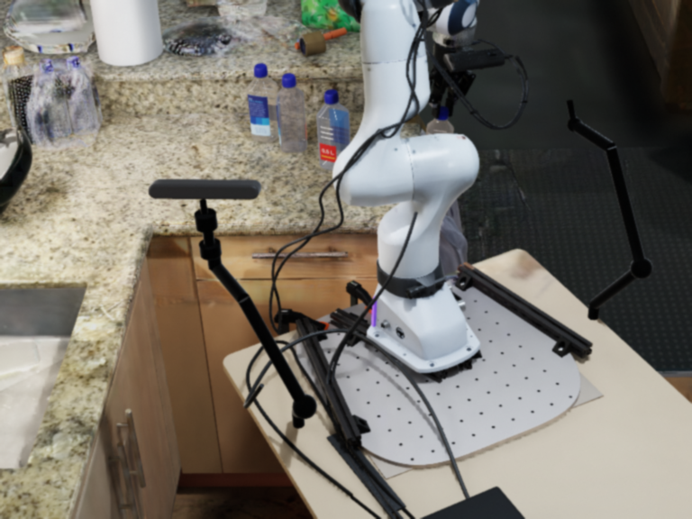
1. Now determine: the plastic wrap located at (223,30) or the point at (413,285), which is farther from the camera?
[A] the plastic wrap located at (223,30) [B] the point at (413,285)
A
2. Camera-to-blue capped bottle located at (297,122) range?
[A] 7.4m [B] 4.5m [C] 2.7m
C
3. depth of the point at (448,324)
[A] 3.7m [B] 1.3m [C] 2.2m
C
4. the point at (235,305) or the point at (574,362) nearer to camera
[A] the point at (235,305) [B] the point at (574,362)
B
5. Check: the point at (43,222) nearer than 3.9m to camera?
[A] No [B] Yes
B
